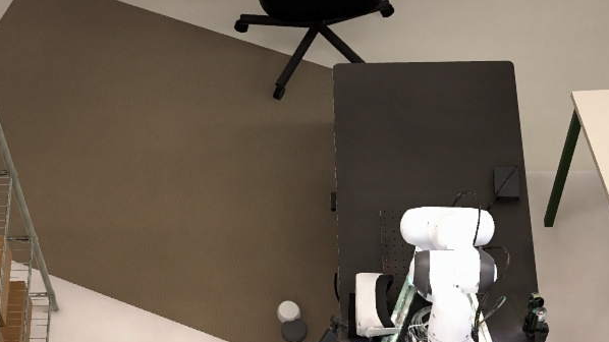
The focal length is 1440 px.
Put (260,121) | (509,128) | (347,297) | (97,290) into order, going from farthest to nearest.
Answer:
(260,121) > (97,290) > (509,128) > (347,297)

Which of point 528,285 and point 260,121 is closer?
point 528,285

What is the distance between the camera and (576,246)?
17.295 feet

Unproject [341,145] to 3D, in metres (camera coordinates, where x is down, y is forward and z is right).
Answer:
(-0.084, 4.668, 0.120)

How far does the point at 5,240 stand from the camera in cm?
424.1

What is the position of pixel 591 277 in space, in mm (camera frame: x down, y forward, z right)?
(381, 5203, 1023)

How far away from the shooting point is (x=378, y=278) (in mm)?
4210

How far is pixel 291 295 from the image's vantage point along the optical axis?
5160 mm

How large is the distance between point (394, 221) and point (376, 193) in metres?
0.122

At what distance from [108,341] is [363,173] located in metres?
1.158

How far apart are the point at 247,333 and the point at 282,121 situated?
91.7cm

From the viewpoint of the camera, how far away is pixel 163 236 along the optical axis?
5293 millimetres

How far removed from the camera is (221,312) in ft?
16.806

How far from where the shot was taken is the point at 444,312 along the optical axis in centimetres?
363.8

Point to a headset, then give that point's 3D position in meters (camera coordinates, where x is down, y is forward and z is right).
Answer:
(371, 324), at (0.439, 4.136, 0.191)

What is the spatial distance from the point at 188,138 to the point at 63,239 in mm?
633

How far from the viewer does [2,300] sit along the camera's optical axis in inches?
176.06

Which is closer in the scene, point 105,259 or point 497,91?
point 497,91
